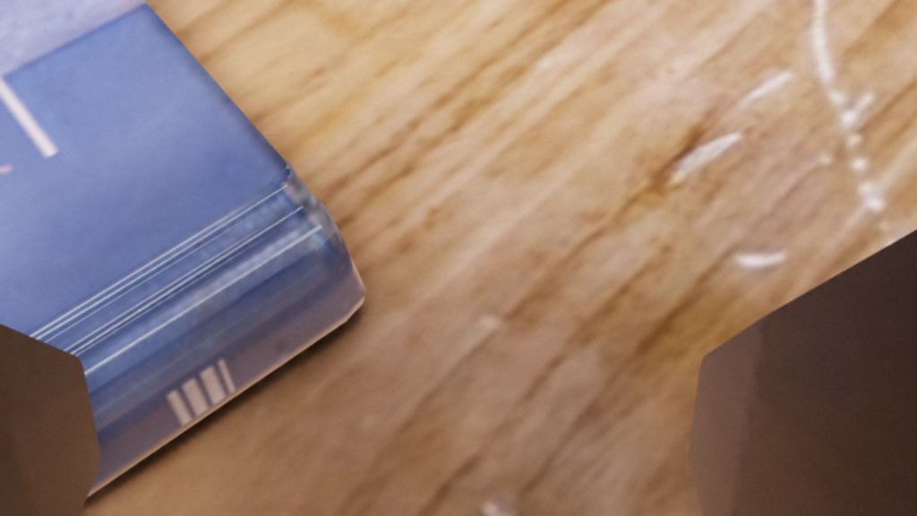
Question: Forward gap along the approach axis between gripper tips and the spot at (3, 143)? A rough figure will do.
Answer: around 2 in

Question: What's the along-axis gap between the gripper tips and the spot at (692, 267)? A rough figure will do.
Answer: around 2 in

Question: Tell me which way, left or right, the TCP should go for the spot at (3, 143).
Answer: left

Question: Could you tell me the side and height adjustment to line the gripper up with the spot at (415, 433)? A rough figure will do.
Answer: right: 0 in and down: 1 in

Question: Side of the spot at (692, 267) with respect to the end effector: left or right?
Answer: right

